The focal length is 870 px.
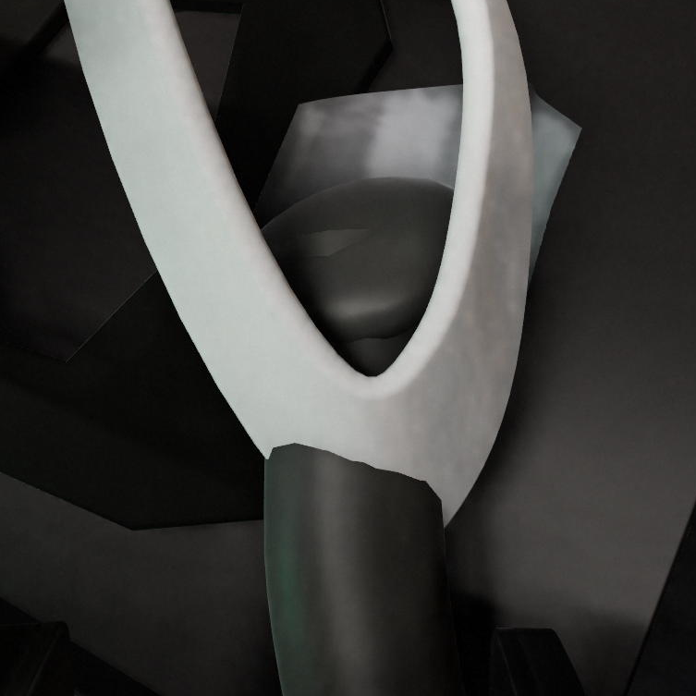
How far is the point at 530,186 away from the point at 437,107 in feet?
0.083

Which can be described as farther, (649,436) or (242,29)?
(242,29)

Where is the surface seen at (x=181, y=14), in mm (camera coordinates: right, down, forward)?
(-31, -63, 160)

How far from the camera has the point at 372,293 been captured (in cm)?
11.0

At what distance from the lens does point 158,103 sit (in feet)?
0.326

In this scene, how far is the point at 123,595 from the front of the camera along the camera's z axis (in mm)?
142

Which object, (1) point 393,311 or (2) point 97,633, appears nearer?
(1) point 393,311

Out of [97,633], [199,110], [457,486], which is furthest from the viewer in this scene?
[97,633]

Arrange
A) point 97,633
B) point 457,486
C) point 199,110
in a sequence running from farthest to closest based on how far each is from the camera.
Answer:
1. point 97,633
2. point 457,486
3. point 199,110

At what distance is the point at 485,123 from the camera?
10.1cm

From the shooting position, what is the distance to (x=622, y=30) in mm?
139

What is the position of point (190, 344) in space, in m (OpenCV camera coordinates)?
(-0.026, -0.001, 0.142)

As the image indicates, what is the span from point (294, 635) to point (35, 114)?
0.363 ft

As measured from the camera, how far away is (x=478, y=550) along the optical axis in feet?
0.426

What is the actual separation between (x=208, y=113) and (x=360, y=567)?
57 millimetres

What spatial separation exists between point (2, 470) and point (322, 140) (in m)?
0.076

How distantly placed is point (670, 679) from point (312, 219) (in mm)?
898

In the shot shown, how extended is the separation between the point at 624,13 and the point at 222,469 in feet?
0.320

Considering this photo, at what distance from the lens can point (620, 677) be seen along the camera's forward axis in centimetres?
12.2

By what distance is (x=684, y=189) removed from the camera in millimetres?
132

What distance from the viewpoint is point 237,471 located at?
13.6 cm

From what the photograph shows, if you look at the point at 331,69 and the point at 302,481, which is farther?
the point at 331,69

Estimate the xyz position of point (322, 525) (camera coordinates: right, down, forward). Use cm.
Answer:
(-0.3, 2.2, 10.8)
